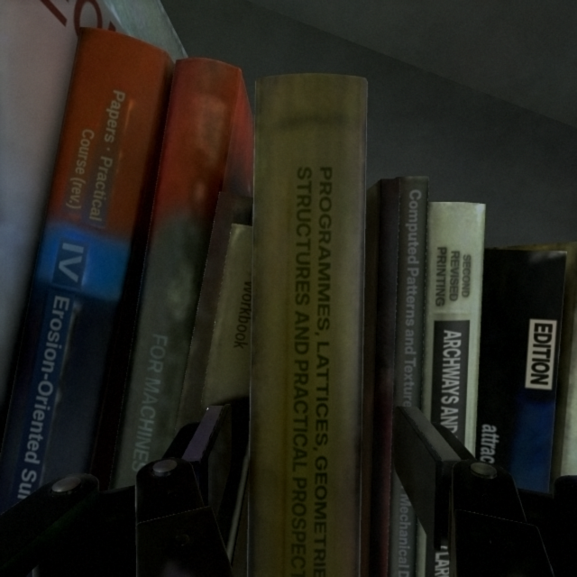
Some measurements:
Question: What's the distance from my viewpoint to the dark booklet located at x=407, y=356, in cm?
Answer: I'd say 15.1 centimeters.

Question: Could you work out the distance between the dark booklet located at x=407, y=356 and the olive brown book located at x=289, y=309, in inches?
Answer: About 2.8 inches.

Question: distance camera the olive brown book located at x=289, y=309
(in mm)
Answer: About 100 millimeters from the camera.

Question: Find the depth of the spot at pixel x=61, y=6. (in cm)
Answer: I'd estimate 14.4 centimeters.

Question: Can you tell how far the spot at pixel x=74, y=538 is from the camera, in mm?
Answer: Its depth is about 75 millimeters.

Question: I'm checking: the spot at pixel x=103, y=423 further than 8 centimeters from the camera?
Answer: yes

